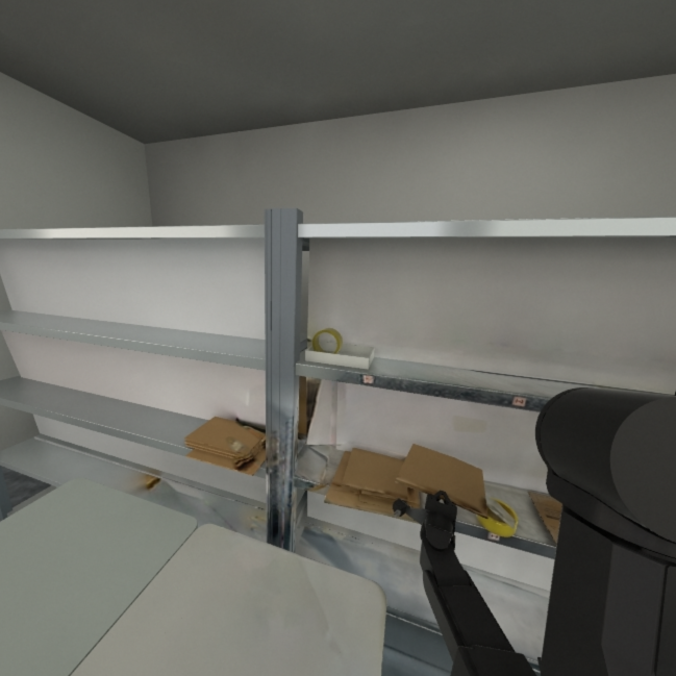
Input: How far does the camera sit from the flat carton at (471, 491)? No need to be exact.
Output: 29 inches.
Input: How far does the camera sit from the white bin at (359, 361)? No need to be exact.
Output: 32 inches.
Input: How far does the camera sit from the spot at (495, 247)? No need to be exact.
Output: 31 inches.
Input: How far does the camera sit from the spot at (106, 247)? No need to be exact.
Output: 46 inches.
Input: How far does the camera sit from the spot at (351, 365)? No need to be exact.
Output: 32 inches.
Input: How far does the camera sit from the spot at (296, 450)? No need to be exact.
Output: 36 inches.
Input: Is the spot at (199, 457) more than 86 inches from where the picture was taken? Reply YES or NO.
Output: NO.
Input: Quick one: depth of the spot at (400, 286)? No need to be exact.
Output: 34 inches.
